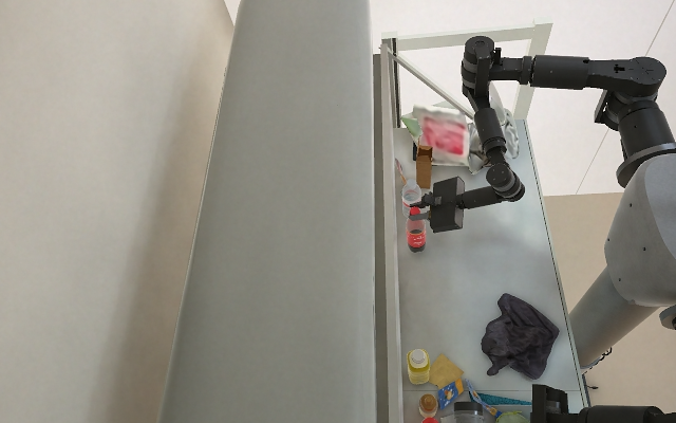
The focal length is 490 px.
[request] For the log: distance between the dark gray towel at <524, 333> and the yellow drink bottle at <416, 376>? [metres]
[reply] ~0.34 metres.
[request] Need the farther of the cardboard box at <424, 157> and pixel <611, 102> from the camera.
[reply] The cardboard box at <424, 157>.
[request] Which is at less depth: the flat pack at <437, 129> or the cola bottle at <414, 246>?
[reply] The cola bottle.
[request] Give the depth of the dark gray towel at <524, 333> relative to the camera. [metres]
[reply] ~1.38 metres.
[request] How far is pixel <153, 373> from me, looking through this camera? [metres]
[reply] ~1.27 metres.
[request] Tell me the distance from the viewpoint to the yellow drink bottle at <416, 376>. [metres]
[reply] ~1.30 metres.
